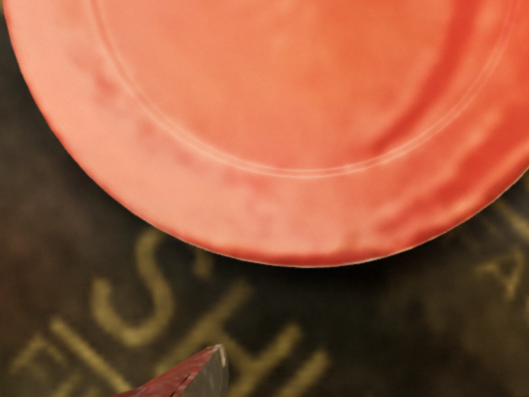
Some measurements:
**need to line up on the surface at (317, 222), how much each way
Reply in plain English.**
The horizontal and vertical correction to target the surface at (317, 222) is 13 mm left and 19 mm up.

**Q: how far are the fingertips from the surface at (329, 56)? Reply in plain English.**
The distance separating the surface at (329, 56) from the fingertips is 61 mm.

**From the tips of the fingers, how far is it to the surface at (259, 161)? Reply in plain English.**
The distance separating the surface at (259, 161) from the fingertips is 47 mm.

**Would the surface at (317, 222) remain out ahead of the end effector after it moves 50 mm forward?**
no

